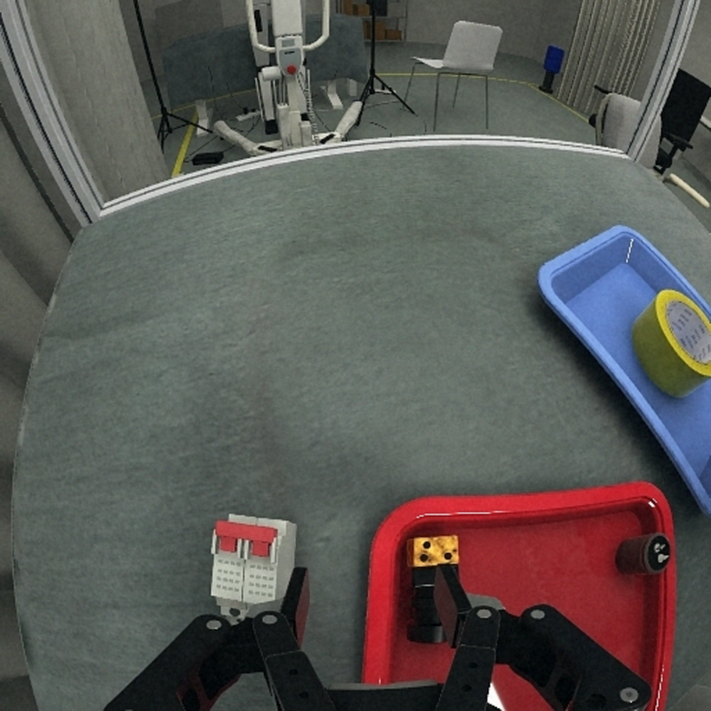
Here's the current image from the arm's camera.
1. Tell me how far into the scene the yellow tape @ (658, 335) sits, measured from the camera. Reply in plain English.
Along the camera's viewing axis, the yellow tape @ (658, 335) is 260mm out.
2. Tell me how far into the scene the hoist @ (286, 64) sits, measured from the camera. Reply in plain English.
Along the camera's viewing axis, the hoist @ (286, 64) is 1211mm out.
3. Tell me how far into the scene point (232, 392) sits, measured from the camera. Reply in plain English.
Along the camera's viewing axis, point (232, 392) is 284mm out.
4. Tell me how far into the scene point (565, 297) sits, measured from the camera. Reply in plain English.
Along the camera's viewing axis, point (565, 297) is 331mm out.
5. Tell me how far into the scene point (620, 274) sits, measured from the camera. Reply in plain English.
Along the camera's viewing axis, point (620, 274) is 361mm out.
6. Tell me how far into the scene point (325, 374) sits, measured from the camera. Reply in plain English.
Along the camera's viewing axis, point (325, 374) is 294mm out.
